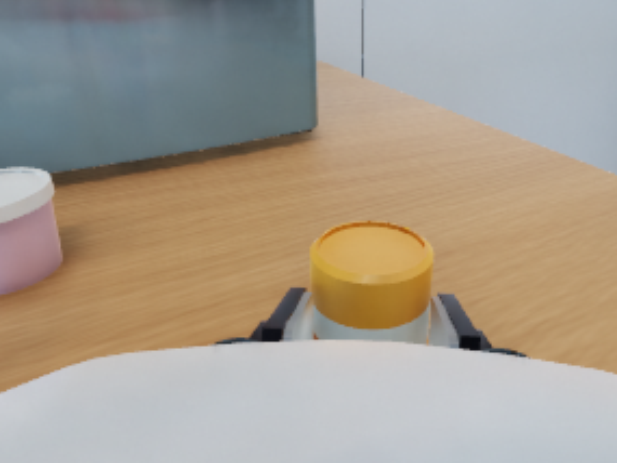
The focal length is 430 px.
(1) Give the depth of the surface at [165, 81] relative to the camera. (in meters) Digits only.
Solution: 0.347
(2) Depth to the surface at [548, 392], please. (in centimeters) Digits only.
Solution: 5.4
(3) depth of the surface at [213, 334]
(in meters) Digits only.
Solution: 0.219
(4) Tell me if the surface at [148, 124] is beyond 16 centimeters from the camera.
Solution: Yes
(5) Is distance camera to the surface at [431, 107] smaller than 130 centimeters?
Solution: Yes
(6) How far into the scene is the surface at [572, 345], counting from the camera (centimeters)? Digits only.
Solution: 19.2
